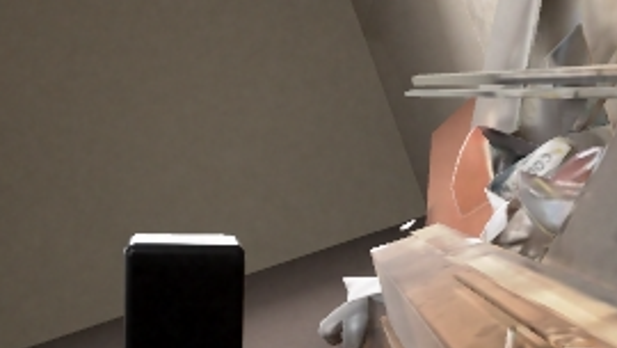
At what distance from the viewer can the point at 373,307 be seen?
196.1 centimetres

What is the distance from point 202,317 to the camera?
0.668 ft

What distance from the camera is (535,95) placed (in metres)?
1.28

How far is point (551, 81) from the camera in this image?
4.209 ft

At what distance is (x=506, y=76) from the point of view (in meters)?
1.44

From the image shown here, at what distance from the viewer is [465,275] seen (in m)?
0.71

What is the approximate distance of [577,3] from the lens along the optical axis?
1668 mm

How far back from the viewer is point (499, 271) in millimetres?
770

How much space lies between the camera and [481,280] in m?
0.67
